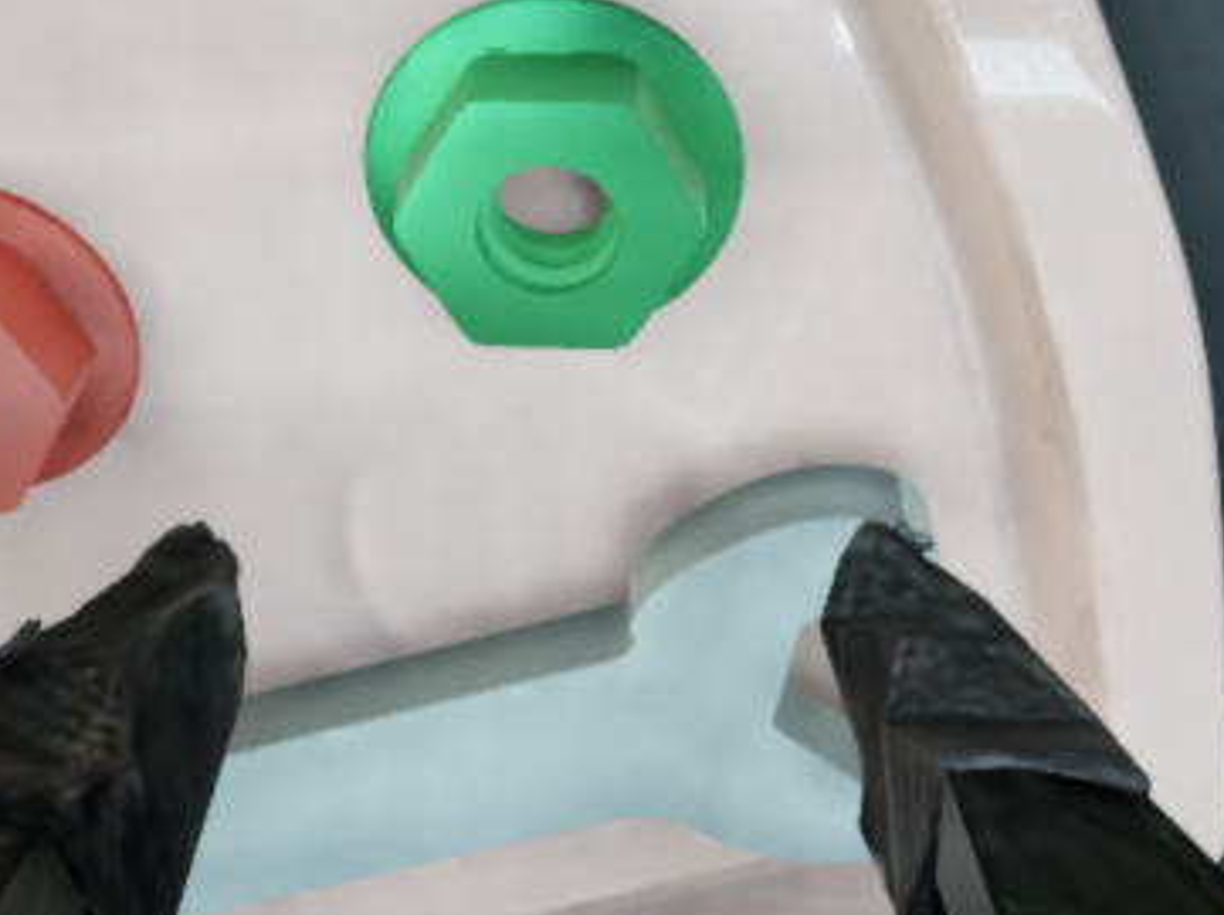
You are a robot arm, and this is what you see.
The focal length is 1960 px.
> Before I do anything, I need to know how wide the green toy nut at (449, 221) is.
Looks like 3.1cm.
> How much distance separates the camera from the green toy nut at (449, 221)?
Looks like 16.6cm.
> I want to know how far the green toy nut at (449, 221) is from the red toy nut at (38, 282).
Best guess: 4.2cm.
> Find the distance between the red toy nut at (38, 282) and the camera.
That's 18.0cm.
